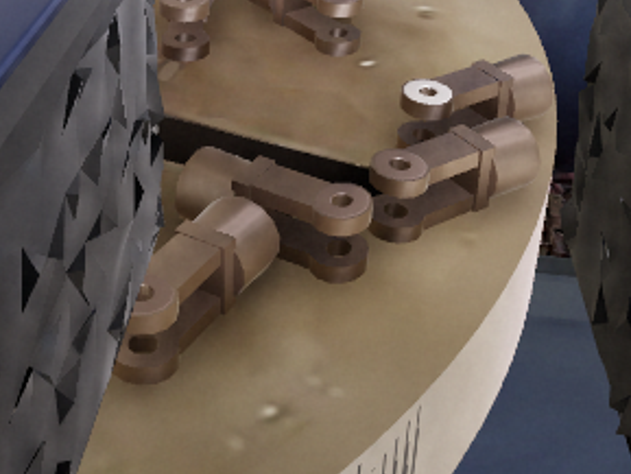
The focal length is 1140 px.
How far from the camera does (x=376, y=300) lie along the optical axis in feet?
0.604

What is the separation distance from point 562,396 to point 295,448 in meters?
0.366

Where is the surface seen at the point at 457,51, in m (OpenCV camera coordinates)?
(0.032, -0.042, 0.256)

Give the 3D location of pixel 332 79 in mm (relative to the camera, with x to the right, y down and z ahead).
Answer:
(4, -34, 243)

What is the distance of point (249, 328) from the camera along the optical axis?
17.7 centimetres

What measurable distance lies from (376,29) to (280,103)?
42mm

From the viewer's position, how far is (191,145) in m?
0.230

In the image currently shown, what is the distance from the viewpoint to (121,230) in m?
0.077

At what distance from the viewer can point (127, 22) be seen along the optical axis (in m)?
0.075

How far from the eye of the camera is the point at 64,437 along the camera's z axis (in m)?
0.065

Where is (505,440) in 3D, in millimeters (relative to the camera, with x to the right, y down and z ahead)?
(86, 91, 524)

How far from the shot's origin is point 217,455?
15.7 centimetres

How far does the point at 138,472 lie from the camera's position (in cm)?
15.4

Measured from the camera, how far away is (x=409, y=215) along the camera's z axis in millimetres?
197

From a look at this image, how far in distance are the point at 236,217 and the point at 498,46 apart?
0.105 metres
